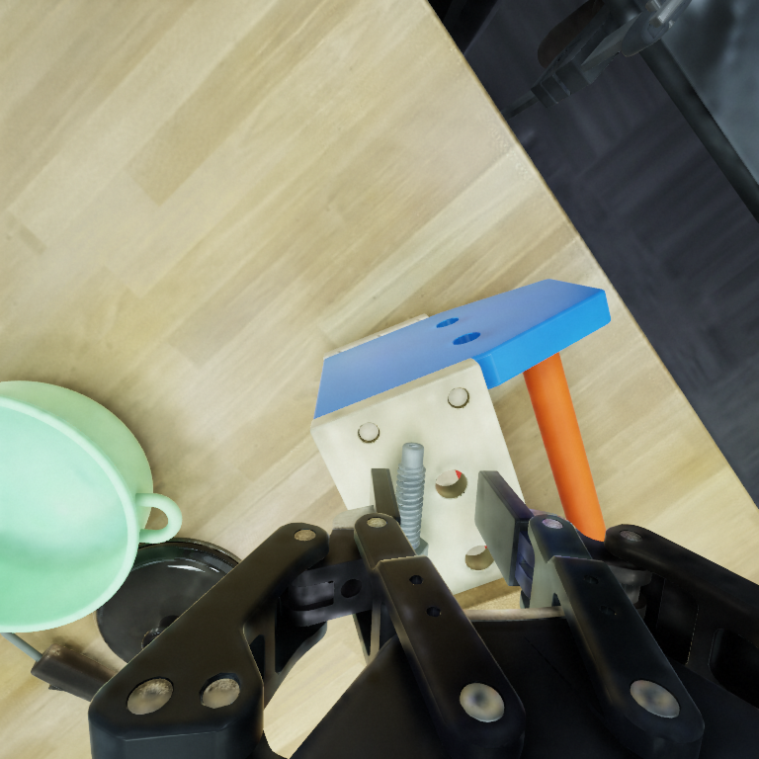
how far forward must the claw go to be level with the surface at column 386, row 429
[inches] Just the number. 0.6
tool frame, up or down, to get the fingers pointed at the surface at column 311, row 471 down
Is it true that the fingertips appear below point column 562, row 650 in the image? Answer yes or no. No
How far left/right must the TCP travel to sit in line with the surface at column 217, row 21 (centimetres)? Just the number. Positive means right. -9.6
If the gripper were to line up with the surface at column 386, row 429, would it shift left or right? left
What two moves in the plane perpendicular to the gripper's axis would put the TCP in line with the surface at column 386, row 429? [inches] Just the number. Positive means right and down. -0.6, -0.8
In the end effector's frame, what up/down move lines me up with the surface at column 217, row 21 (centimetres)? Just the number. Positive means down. -21.1
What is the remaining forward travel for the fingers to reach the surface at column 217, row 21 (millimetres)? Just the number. 115
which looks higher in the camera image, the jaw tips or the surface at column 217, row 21 The surface at column 217, row 21
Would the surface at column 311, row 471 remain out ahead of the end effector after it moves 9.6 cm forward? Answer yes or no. Yes
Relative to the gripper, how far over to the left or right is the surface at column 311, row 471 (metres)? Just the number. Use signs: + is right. -0.058
